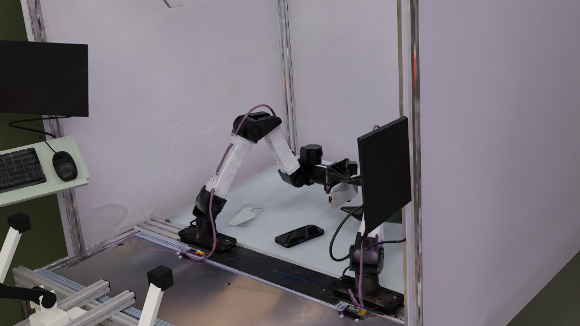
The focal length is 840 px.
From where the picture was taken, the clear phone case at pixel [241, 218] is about 2.8 m away.
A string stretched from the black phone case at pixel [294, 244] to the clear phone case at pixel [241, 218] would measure 0.3 m.
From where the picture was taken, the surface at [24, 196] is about 2.3 m away.
